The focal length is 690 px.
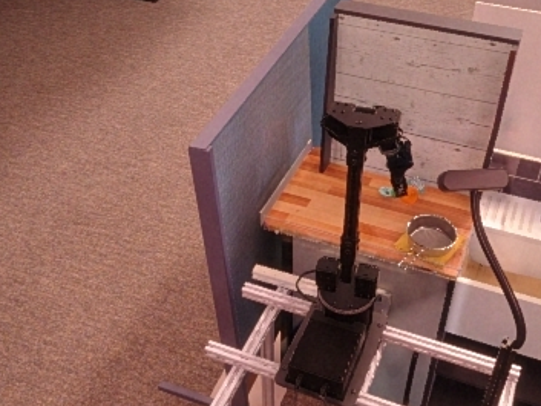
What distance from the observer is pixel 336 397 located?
105.0 centimetres

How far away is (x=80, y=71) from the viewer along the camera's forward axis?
2913 mm

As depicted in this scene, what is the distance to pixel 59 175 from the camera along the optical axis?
2365 mm

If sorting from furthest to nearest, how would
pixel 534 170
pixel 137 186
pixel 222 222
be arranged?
pixel 137 186, pixel 534 170, pixel 222 222

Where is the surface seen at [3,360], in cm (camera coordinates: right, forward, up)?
(-67.7, 177.1, -40.2)

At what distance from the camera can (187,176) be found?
2.35 m

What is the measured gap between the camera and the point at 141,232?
7.025ft

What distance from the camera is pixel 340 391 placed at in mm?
1041

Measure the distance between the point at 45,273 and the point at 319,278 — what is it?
1171 millimetres

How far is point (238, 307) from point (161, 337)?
0.47 meters

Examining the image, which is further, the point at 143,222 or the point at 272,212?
the point at 143,222

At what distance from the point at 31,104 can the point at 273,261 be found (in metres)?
1.55

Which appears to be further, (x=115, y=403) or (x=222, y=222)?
(x=115, y=403)

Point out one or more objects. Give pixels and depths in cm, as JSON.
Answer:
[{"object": "silver metal saucepan", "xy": [436, 232], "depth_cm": 133.8}]

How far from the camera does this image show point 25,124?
8.545ft

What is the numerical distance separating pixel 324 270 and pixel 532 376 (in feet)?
2.23

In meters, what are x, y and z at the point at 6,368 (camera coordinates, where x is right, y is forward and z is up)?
(-0.663, 1.753, -0.417)

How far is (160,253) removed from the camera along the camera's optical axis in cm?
206.8
